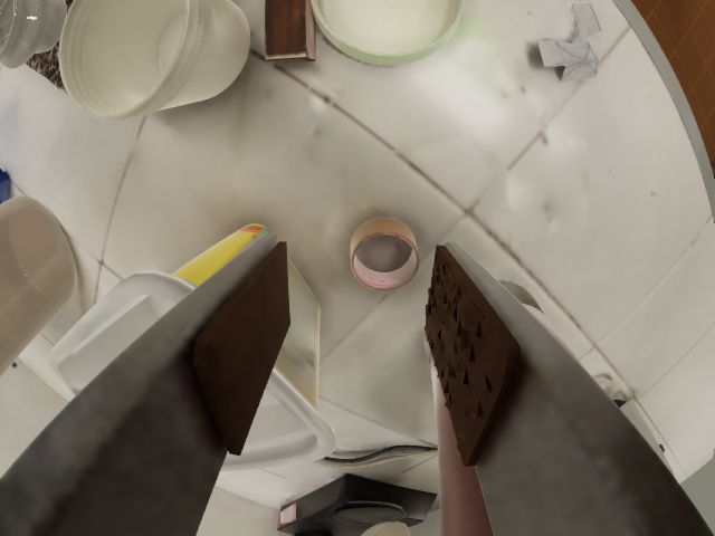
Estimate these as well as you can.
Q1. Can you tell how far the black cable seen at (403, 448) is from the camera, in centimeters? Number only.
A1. 24.7

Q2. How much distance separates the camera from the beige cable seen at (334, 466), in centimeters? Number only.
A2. 23.9

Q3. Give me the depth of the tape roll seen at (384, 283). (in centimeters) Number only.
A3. 15.5

